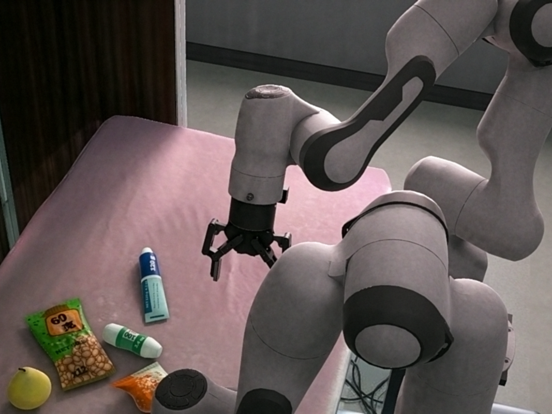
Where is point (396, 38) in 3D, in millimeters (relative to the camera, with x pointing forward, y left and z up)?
(1411, -188, 264)

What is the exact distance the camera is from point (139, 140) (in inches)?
85.88

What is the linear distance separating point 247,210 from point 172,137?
80.7 centimetres

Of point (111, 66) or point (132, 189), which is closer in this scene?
point (132, 189)

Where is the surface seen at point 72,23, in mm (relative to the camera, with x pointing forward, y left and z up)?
(2191, 490, 442)

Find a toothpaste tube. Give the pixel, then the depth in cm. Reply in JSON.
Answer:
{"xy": [153, 297], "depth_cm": 179.7}

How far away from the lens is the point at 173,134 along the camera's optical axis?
220.5cm

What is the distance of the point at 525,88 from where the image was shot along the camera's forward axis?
4.814ft

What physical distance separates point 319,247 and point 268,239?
18.20 inches

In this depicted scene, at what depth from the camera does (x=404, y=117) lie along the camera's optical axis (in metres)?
1.378

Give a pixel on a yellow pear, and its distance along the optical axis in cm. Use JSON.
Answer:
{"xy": [28, 393], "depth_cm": 156.7}

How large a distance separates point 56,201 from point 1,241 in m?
0.552

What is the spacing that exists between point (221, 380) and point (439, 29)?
74.8cm

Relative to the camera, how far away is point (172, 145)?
2176 mm

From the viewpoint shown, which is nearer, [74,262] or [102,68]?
[74,262]

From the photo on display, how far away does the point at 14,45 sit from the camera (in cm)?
220.0

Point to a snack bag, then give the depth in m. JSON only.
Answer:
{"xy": [70, 336], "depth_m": 1.695}

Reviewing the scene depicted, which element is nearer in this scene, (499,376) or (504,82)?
(499,376)

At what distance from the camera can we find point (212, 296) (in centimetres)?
182.7

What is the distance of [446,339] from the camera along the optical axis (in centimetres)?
94.0

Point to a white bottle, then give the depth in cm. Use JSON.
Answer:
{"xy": [144, 343], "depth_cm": 168.4}
